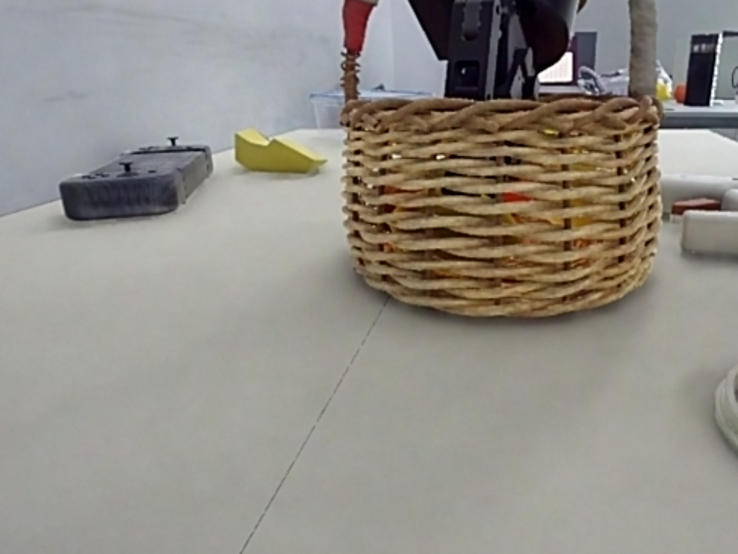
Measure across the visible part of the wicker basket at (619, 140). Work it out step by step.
Physical span ~ 19.8 cm
Edge pixels: (344, 60), (656, 67)
Apparent span = sqrt((656 - 344)**2 + (67 - 60)**2) = 312 px
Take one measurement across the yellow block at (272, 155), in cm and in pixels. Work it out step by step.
Physical span ~ 10.9 cm
Edge pixels: (234, 144), (316, 168)
Apparent span = sqrt((316 - 234)**2 + (168 - 144)**2) = 85 px
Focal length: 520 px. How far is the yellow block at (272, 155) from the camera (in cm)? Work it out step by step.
Distance from the camera = focal length * physical span / apparent span = 520 * 10.9 / 85 = 66.7 cm
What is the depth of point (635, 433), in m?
0.189
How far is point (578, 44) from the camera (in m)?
2.046
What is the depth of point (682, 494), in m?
0.162
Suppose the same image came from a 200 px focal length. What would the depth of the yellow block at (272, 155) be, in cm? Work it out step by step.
Distance from the camera = focal length * physical span / apparent span = 200 * 10.9 / 85 = 25.6 cm
